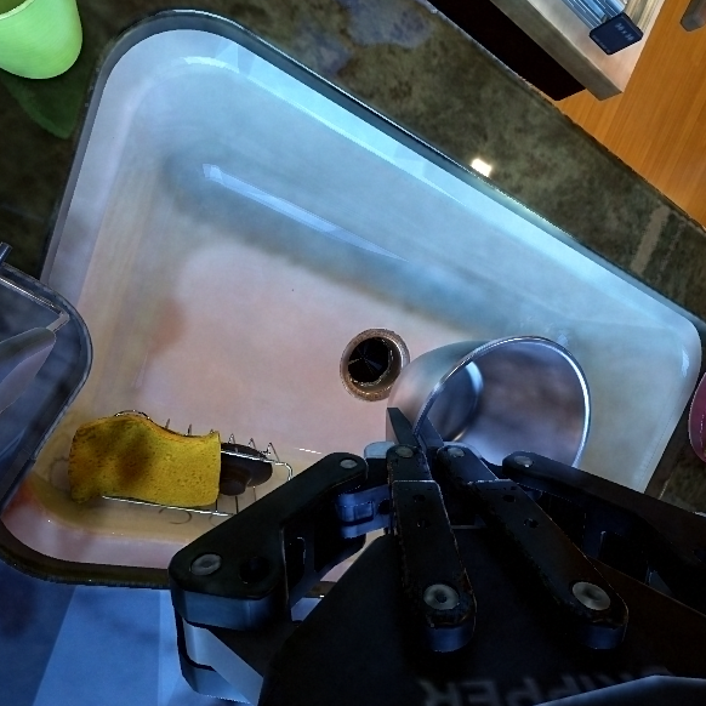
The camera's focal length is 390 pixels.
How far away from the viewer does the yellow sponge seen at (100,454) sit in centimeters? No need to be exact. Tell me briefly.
Maybe 34 cm.

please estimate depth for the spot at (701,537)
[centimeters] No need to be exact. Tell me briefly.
Around 9 cm.

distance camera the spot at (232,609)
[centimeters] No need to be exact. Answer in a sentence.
The spot at (232,609) sits about 7 cm away.

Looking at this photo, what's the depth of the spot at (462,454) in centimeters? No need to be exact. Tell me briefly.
Somewhere near 12 cm.

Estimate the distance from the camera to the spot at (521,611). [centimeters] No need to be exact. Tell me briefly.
Approximately 7 cm.

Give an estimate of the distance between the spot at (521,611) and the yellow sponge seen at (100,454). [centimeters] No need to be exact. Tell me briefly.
Close to 37 cm.

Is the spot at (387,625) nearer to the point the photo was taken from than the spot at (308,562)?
Yes

